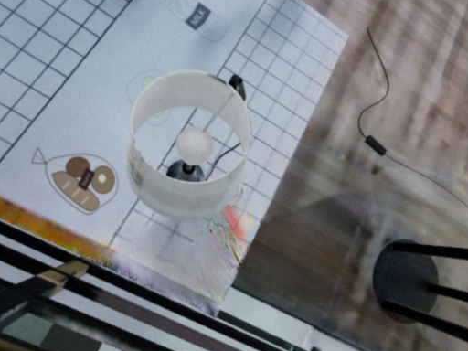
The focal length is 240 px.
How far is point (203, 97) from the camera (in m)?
0.396
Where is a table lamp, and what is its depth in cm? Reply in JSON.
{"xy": [175, 187], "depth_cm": 29.4}
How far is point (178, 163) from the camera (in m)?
0.624
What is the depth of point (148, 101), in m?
0.339
